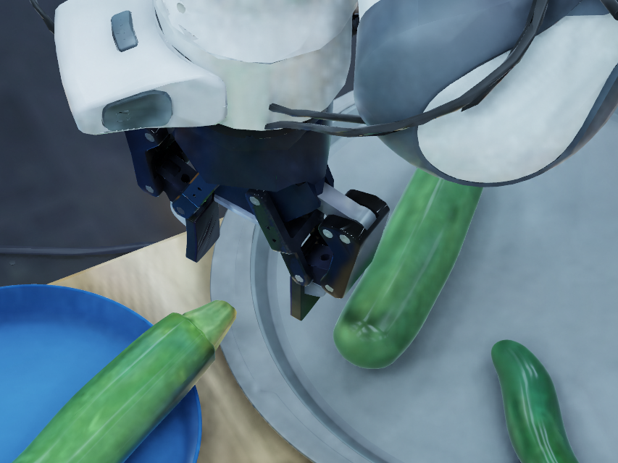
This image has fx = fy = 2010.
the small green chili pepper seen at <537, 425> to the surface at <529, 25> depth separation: 13.5 in
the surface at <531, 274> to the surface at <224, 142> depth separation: 9.8 in
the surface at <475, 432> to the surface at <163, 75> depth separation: 9.0 in
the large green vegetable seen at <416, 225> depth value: 44.0 in
